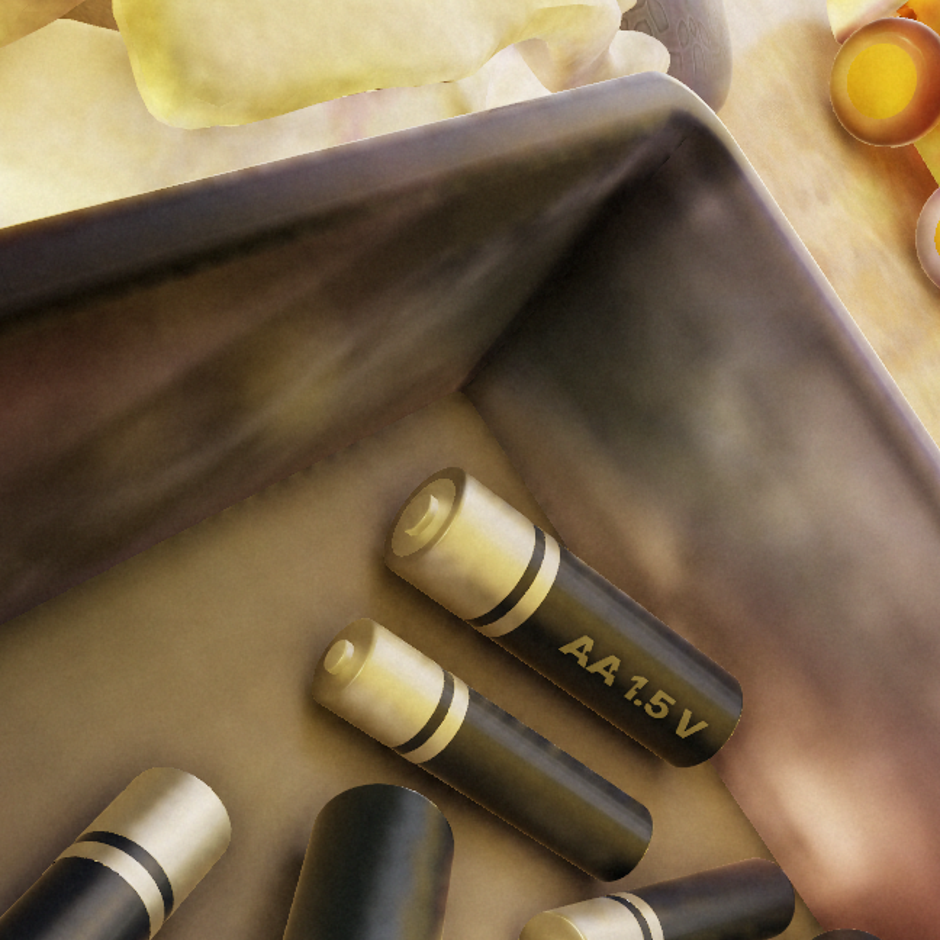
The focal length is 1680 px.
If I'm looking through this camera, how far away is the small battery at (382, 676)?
0.172 m
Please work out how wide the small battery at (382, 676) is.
0.010 m
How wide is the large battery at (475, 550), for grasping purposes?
0.014 m
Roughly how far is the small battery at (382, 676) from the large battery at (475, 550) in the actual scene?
0.023 m
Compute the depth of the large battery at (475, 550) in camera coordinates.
0.189 m
